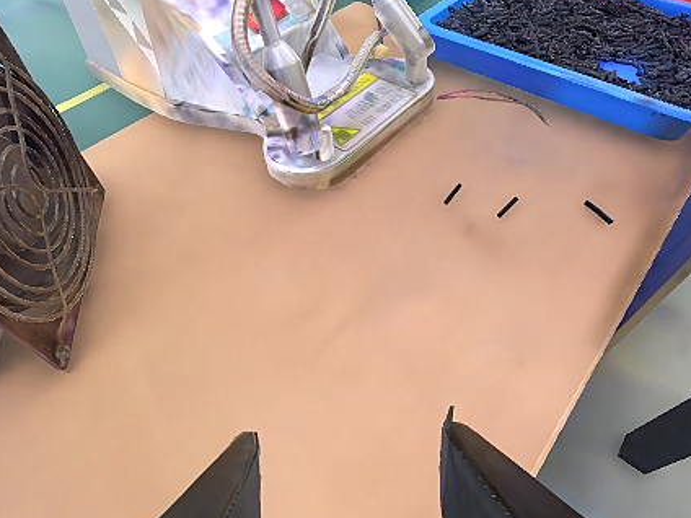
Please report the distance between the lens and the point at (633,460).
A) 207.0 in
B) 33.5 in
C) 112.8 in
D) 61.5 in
B)
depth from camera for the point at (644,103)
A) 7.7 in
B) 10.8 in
B)
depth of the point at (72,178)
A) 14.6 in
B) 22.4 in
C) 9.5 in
C)
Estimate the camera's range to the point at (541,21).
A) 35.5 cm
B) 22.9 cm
A)
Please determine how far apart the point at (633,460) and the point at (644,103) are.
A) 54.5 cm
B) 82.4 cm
B)
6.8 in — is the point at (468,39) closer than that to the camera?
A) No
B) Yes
A)
